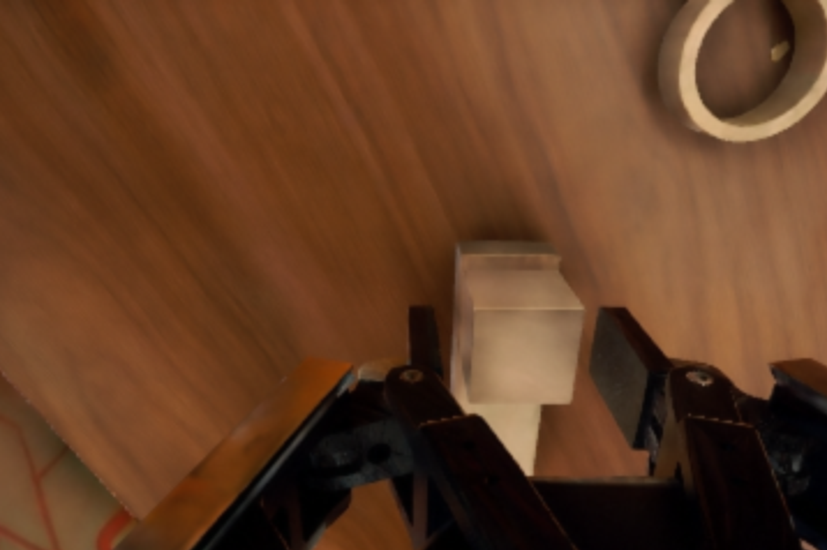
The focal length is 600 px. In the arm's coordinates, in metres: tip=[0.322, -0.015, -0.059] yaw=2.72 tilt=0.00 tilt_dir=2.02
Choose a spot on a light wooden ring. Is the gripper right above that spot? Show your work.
Light wooden ring: pixel (809, 84)
Spot straight below the gripper: (503, 313)
Error right in the image: about 0.074 m
Error up in the image: about 0.064 m
Image right, in the arm's axes = (cos(yaw), sin(yaw)) = (cos(2.72), sin(2.72)) = (-0.912, 0.409)
Image up, in the arm's axes = (-sin(yaw), cos(yaw)) = (-0.409, -0.912)
Move = error right * image right + error up * image up = 0.074 * (-0.912, 0.409) + 0.064 * (-0.409, -0.912) = (-0.094, -0.028) m
Goal = tip + move = (0.322, -0.015) + (-0.094, -0.028) = (0.228, -0.043) m
Distance to move = sqrt((-0.094)^2 + (-0.028)^2) = 0.098 m
Lined up (within 0.02 m)? 0.098 >= 0.02, so no
